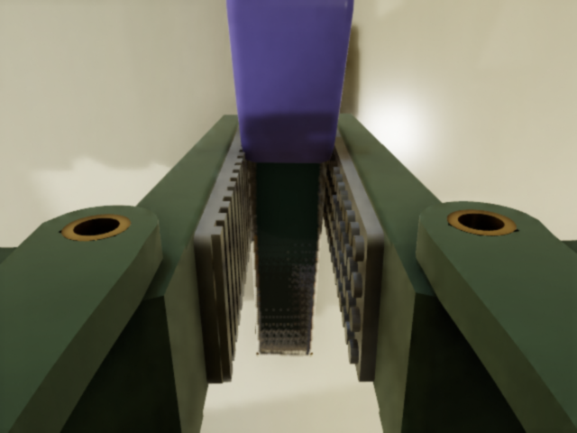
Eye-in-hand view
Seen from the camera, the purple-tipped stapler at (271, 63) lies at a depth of 7.8 cm.
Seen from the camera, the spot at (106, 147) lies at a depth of 13.3 cm.
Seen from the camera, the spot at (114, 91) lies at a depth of 12.8 cm.
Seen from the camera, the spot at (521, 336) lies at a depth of 2.9 cm.
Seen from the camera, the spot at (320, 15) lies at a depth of 7.4 cm.
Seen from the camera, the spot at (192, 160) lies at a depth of 8.1 cm.
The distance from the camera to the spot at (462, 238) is 4.1 cm.
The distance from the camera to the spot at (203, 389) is 6.0 cm.
